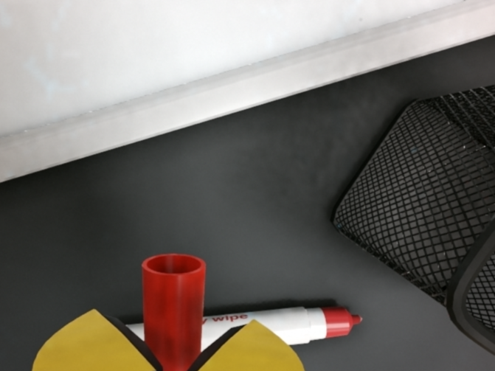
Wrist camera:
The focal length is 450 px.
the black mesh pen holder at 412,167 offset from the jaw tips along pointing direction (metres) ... 0.083
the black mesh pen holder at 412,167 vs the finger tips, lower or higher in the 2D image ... higher
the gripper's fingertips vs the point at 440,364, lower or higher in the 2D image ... higher
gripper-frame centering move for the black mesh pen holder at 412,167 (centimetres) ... 11.0 right, 3.2 up
